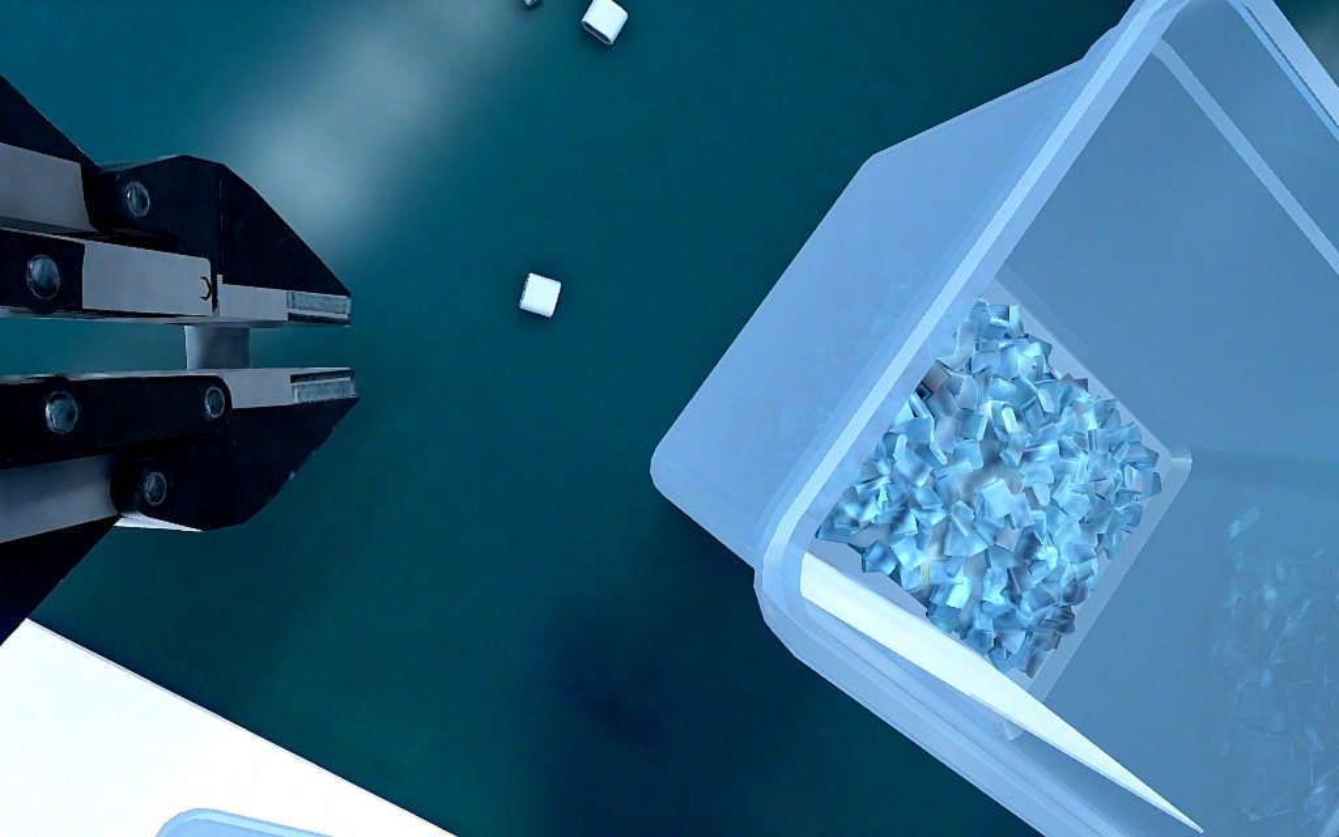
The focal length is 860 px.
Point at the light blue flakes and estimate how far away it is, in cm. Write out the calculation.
Position in the image: (997, 440)
Edge pixels: (961, 497), (1026, 426)
Apparent size = sqrt((1026 - 961)^2 + (497 - 426)^2) = 96 px
True size: about 3.4 cm
Distance = focal length * true size / apparent size = 860 * 3.4 / 96 = 30.5 cm
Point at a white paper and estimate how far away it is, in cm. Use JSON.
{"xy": [823, 580], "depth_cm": 22.2}
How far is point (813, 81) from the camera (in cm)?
27.8
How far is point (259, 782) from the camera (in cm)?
24.5
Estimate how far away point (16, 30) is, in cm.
21.4
